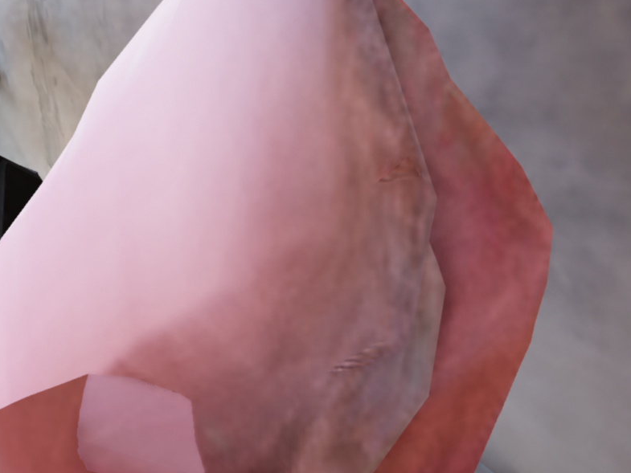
The nearer to the camera, of the surface at (123, 40) and the surface at (47, 452), is the surface at (47, 452).
From the viewpoint of this photo, the surface at (32, 84) is 1.089 m away.
In camera coordinates, the surface at (537, 343) has a depth of 0.520 m.
The surface at (69, 159) sits 0.060 m from the camera.
